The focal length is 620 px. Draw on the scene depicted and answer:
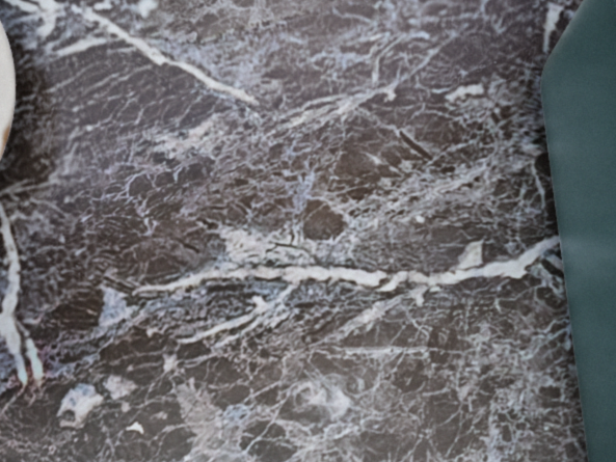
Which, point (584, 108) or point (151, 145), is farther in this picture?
point (151, 145)

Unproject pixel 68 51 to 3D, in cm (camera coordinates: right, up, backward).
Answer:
(-9.8, 7.3, -25.1)

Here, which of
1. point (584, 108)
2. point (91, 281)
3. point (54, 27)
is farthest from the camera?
point (54, 27)

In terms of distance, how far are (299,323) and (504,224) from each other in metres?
0.089

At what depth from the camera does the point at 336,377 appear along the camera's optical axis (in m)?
0.227

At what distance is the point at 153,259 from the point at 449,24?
0.155m

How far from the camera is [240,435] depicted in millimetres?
222

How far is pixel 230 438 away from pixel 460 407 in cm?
8.5

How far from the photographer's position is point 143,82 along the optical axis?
0.818ft

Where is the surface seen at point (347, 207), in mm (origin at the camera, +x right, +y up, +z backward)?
(15, 9, -241)

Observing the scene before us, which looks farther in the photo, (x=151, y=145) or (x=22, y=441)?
(x=151, y=145)

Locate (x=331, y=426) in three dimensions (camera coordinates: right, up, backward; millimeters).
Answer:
(9, -71, -223)

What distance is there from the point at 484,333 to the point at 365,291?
47mm

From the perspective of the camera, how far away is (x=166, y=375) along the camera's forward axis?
0.225 m

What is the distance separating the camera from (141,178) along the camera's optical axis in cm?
24.1

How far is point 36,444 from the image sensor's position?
0.219 metres

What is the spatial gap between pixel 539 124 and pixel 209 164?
134 mm

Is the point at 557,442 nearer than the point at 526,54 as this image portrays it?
Yes

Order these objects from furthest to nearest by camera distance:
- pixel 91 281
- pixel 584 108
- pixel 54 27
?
pixel 54 27, pixel 91 281, pixel 584 108

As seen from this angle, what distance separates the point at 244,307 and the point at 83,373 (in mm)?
63

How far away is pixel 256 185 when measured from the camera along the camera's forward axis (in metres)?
0.241

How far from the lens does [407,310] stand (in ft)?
0.763

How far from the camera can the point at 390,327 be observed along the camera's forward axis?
0.231m
